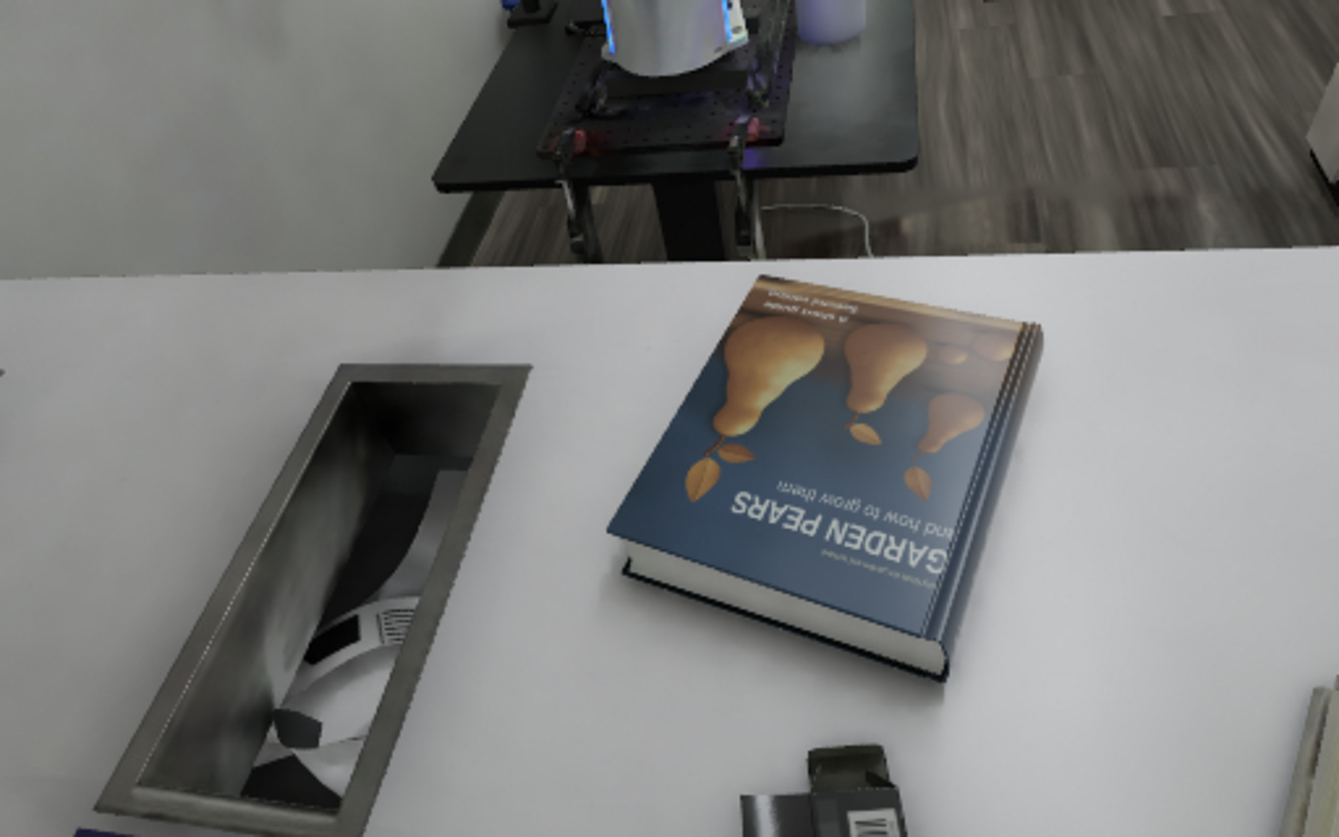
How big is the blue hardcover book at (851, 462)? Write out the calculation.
Actual size ≈ 19.6 cm
Edge pixels: (677, 412), (998, 506)
Size in the image = √((998 - 677)² + (506 - 412)²) = 334 px
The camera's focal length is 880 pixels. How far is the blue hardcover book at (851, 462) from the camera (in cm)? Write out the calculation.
Depth = focal length · actual size / size in the image = 880 · 19.6 / 334 = 51.6 cm
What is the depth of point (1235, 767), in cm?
41.1
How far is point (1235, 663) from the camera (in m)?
0.442
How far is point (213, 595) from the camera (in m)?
0.573
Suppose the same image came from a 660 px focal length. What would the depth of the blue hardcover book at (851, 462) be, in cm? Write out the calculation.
Depth = focal length · actual size / size in the image = 660 · 19.6 / 334 = 38.7 cm
